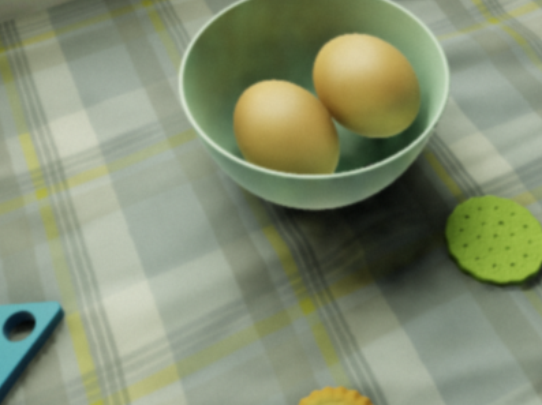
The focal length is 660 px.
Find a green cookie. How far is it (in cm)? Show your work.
Location: (481, 228)
Endpoints: (449, 215), (541, 267)
Size in the image = sqrt((541 - 449)**2 + (267 - 215)**2) = 106 px
True size ~ 4.4 cm
Depth = focal length * true size / size in the image = 660 * 4.4 / 106 = 27.4 cm
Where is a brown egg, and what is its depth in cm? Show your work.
Location: (387, 96)
Endpoints: (325, 45), (407, 126)
Size in the image = sqrt((407 - 325)**2 + (126 - 45)**2) = 115 px
True size ~ 5.4 cm
Depth = focal length * true size / size in the image = 660 * 5.4 / 115 = 31.0 cm
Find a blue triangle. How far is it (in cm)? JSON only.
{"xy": [3, 349], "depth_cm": 25.8}
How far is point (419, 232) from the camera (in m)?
0.295
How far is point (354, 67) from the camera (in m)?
0.289
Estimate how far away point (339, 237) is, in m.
0.291
